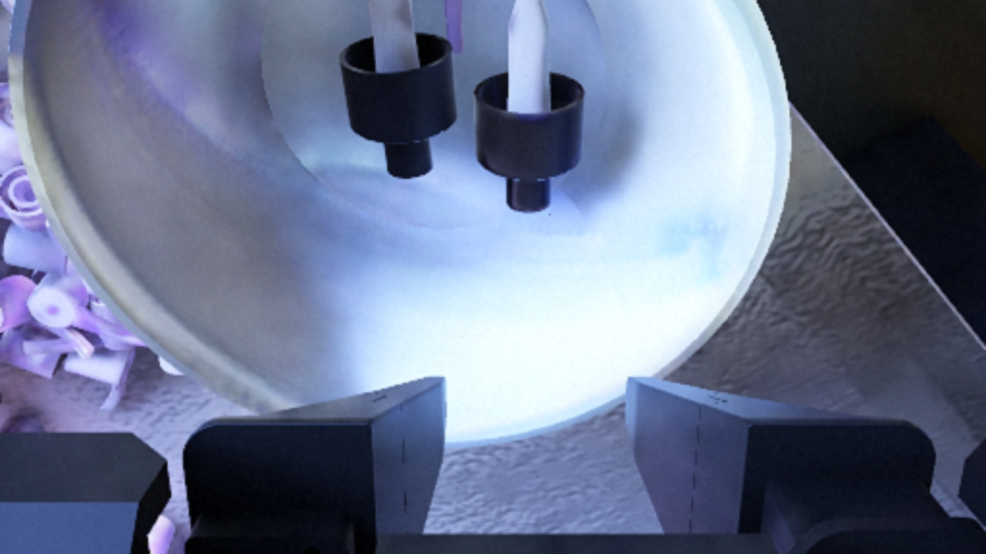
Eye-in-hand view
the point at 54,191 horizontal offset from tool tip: left by 11 cm
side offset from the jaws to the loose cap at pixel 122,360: left by 14 cm
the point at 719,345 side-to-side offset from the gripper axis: right by 7 cm
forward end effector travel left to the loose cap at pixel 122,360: 9 cm
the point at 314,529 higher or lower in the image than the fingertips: lower
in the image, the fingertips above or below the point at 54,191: below
